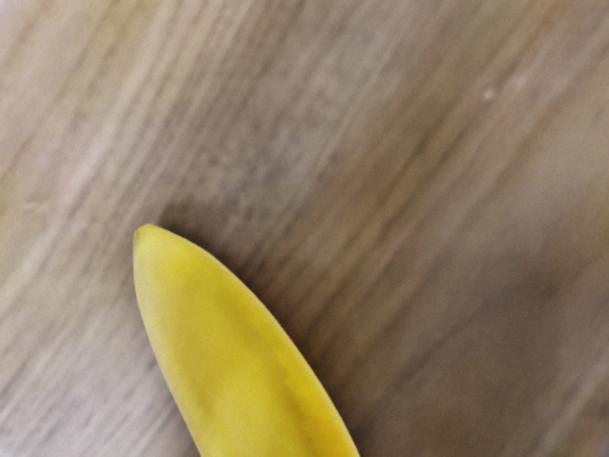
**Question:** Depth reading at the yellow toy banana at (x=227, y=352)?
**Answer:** 132 millimetres

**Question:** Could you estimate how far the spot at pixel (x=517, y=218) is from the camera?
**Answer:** 162 millimetres

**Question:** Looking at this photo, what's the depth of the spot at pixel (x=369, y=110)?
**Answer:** 165 millimetres

